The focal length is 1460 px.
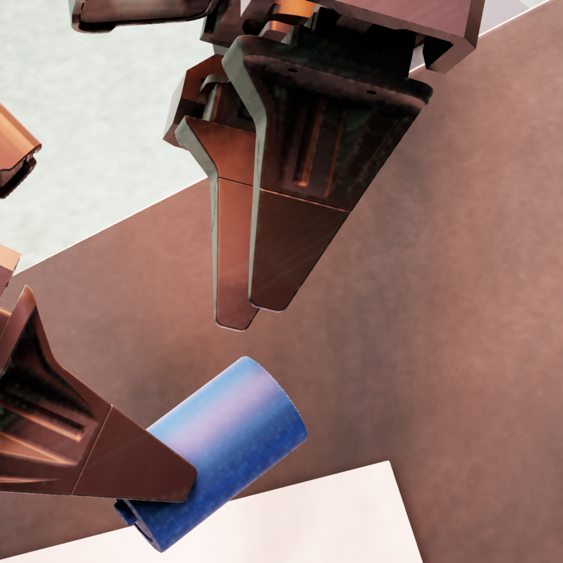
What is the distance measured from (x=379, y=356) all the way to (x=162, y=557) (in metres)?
0.135

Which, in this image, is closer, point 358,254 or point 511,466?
point 511,466

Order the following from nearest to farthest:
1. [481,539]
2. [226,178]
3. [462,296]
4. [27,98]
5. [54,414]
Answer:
[54,414] → [226,178] → [481,539] → [462,296] → [27,98]

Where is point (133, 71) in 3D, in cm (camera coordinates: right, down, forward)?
(-21.4, -30.2, 211.2)

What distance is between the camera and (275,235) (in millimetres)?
432

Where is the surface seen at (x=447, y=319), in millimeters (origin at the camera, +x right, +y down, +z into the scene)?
(75, 17, 663)

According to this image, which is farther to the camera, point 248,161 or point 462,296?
point 462,296

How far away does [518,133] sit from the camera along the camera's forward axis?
0.734 metres

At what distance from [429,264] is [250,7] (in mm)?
301

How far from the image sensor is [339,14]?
0.414 m

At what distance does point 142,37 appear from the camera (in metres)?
2.160

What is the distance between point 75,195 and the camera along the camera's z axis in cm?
196.2

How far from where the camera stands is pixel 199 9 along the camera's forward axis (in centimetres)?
48.9

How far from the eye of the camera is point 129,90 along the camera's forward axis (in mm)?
2086

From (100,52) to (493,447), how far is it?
1.624m

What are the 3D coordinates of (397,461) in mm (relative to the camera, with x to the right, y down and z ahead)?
(49, 76, 618)

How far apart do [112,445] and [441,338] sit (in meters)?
0.266

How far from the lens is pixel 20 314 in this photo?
395mm

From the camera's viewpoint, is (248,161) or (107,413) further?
(248,161)

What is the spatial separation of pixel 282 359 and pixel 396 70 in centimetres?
25.9

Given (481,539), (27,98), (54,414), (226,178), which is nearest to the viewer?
(54,414)

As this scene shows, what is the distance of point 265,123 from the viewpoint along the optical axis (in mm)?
427

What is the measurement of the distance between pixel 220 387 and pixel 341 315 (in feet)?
0.750
